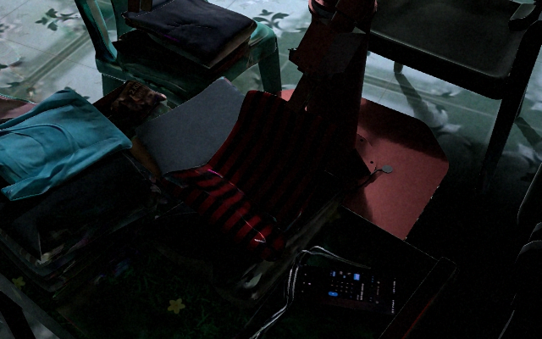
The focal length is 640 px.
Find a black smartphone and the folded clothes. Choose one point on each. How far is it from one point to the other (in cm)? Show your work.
Black smartphone: pixel (375, 302), depth ≈ 104.7 cm
Folded clothes: pixel (74, 239), depth ≈ 99.2 cm
Gap across the image ≈ 48.6 cm
Depth gap = 104.7 − 99.2 = 5.5 cm
Distance = √(gap across the image² + depth gap²) = √(48.6² + 5.5²) = 48.9 cm
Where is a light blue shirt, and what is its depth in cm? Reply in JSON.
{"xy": [69, 136], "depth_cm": 107.7}
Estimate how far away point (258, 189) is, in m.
1.088
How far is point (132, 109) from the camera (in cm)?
136.9
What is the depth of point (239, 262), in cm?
100.7
